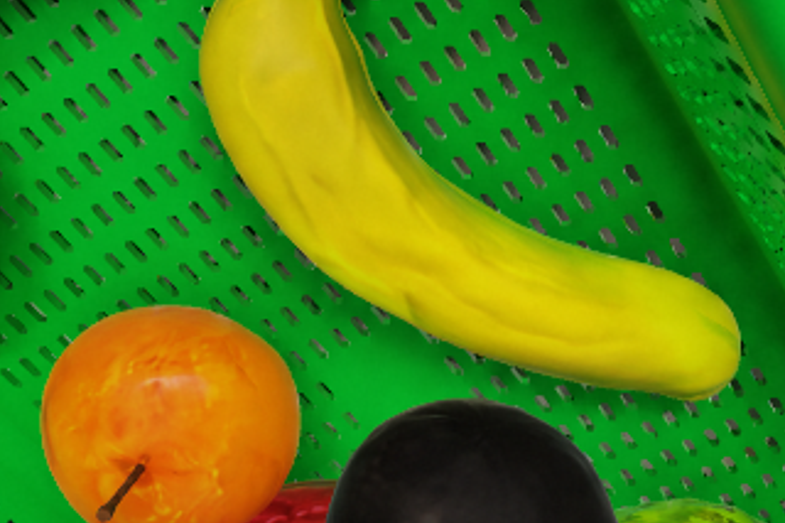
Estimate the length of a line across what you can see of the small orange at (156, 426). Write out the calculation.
Physical size ≈ 5.9 cm
Opposite edges: (39, 426), (299, 426)
Size in the image = 299 − 39 = 260 px
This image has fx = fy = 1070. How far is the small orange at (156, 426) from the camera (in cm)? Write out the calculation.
Distance = focal length × physical size / size in the image = 1070 × 5.9 / 260 = 24.3 cm
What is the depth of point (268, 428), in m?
0.252
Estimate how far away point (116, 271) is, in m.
0.263
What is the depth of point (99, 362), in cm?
24.2
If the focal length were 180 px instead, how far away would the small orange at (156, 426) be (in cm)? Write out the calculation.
Distance = focal length × physical size / size in the image = 180 × 5.9 / 260 = 4.1 cm
